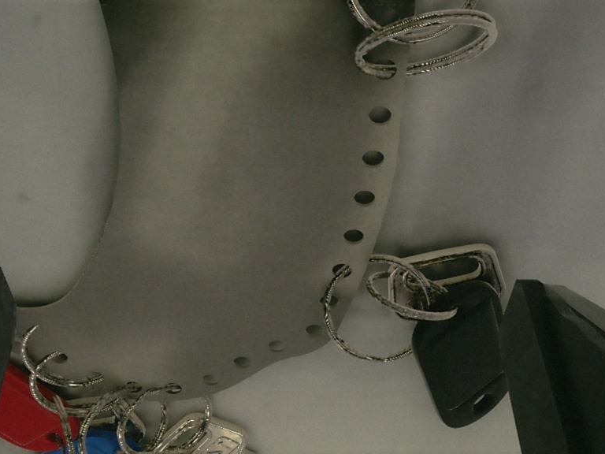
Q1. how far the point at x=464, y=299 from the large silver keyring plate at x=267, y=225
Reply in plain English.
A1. ~1.6 inches

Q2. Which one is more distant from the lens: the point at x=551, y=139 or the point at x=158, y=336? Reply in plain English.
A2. The point at x=158, y=336 lies farther out.

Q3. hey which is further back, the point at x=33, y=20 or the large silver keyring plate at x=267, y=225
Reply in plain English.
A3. The large silver keyring plate at x=267, y=225 is farther.

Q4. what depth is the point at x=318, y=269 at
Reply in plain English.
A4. About 7.4 inches from the camera.

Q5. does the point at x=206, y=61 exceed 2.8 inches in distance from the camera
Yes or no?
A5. Yes

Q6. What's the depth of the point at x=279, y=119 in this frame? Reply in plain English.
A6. About 6.4 inches.

